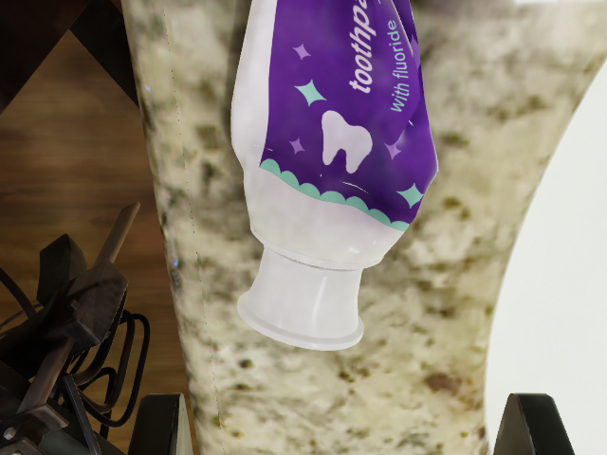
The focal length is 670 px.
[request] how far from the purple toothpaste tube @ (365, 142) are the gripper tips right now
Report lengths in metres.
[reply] 0.053 m.
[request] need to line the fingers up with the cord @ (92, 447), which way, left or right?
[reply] Left.
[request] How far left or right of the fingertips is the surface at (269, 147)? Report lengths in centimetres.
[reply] Left by 1.5 cm.
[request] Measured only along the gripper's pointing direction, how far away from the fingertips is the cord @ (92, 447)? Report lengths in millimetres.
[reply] 177 mm.
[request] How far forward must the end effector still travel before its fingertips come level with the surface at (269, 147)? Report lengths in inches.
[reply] 2.1 in.
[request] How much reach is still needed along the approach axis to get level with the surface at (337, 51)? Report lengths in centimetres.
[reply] 4.0 cm.
